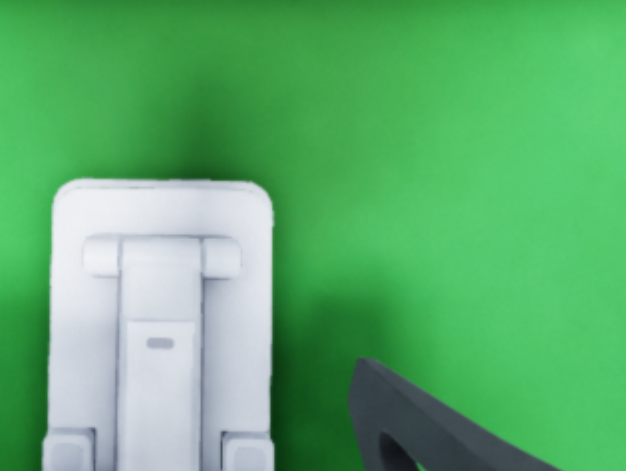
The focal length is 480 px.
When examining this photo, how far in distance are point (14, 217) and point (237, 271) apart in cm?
7.1

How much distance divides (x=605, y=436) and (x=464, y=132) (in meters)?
0.103

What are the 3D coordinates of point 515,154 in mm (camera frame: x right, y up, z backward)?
(55, 26, -180)

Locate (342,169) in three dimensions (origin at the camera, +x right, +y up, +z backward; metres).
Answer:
(0.004, 0.021, -0.162)

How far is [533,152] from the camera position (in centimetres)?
18.1

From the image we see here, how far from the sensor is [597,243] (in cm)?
18.8

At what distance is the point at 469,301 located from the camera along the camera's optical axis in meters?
0.175

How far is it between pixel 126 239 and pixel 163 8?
0.246 feet

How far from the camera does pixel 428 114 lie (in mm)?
170

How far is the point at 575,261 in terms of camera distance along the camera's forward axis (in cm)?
18.6

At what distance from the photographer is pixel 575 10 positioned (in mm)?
185

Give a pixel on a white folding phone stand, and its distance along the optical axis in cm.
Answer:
[167,320], 12.8 cm

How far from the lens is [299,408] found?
0.520 ft

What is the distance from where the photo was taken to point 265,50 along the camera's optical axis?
15.3cm

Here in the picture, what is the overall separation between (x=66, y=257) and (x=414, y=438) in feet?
0.309
